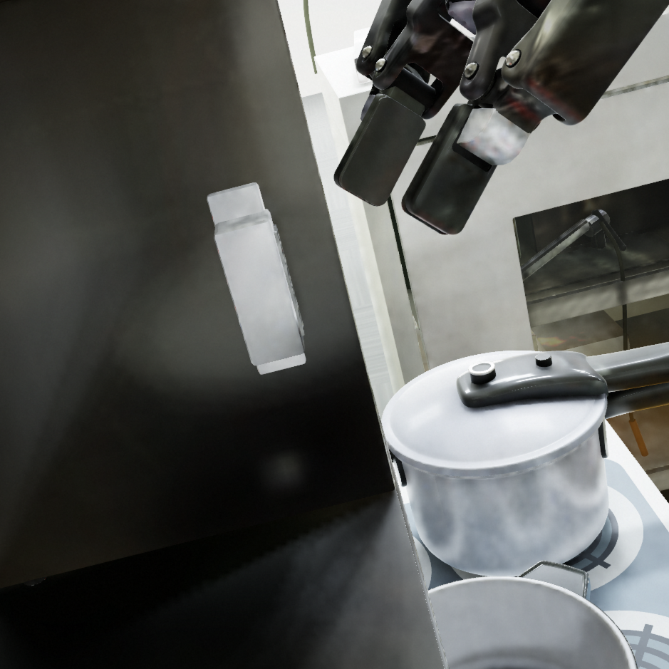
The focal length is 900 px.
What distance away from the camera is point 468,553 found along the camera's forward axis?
1.680 feet

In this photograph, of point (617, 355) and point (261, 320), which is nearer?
point (261, 320)

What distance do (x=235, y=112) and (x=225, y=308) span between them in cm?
5.0

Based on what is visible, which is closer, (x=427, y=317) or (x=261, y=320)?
(x=261, y=320)

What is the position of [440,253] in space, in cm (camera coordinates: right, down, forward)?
(11.0, -8.4, 93.6)

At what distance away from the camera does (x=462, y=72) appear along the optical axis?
33.5 cm

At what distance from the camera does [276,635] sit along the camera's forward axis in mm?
218

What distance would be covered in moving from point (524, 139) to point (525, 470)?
23.9 centimetres

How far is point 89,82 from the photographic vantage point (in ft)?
0.68

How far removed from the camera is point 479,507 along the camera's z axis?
0.49 m

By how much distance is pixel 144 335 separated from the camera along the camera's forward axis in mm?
234

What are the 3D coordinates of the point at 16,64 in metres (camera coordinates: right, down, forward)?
(-0.072, -0.062, 0.205)

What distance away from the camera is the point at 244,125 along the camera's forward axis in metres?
0.21

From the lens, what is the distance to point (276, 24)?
20.7 cm

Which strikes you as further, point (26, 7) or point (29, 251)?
point (29, 251)

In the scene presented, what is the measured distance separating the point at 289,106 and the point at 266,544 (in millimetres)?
119

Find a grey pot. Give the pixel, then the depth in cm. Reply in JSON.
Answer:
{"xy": [519, 501], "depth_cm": 48.6}

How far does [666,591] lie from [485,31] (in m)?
0.33
